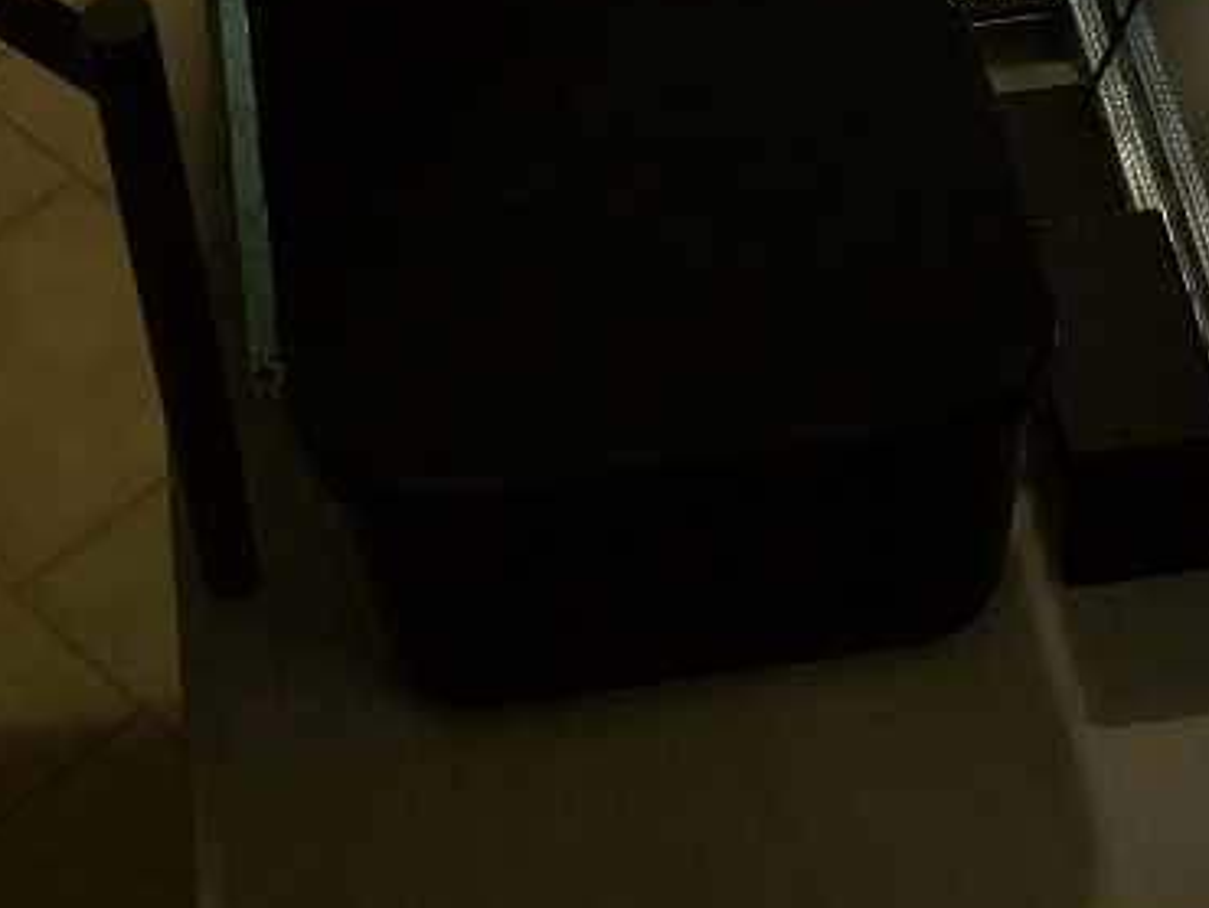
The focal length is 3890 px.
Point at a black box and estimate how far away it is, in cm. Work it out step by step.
Pixel: (625, 145)
Endpoints: (275, 269), (1012, 161)
Size in pixels = √((1012 - 275)² + (269 - 161)²) = 745 px
Physical size ≈ 35.5 cm
Distance = focal length × physical size / size in pixels = 3890 × 35.5 / 745 = 185.4 cm
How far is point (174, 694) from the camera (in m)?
2.83
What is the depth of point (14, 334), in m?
3.10
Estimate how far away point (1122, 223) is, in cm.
194.7
